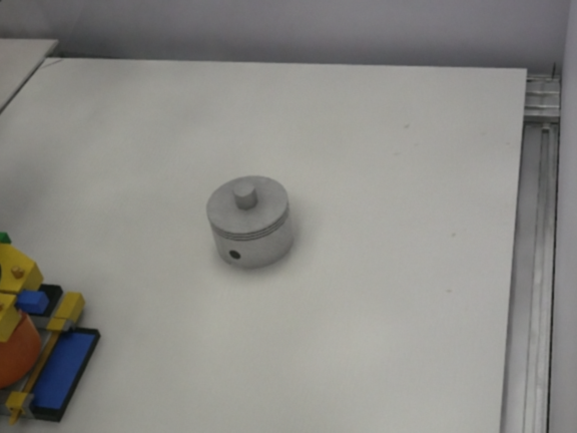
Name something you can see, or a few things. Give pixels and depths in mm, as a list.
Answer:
- piston (268, 237): 796 mm
- yellow half ring (4, 311): 655 mm
- yellow bar (54, 336): 768 mm

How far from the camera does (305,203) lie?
2.900 ft

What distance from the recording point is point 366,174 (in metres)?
0.906

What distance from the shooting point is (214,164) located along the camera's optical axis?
0.956 m

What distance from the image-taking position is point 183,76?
1.109 m

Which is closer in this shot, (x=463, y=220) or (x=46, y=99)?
(x=463, y=220)

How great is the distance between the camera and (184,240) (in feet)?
2.845

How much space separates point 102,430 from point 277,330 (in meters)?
0.185

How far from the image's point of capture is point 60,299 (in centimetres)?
82.7

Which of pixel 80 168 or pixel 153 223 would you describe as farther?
pixel 80 168

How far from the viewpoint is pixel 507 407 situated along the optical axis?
708 millimetres

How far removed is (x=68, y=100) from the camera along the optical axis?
3.618 ft

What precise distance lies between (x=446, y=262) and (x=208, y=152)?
33.9 centimetres

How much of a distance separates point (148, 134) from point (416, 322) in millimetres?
457

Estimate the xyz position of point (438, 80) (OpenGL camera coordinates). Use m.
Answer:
(0.194, 0.176, -1.021)

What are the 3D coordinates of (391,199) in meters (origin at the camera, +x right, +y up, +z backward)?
(0.113, 0.018, -0.870)

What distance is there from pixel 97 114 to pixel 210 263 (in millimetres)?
346

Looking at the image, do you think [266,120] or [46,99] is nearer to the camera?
[266,120]
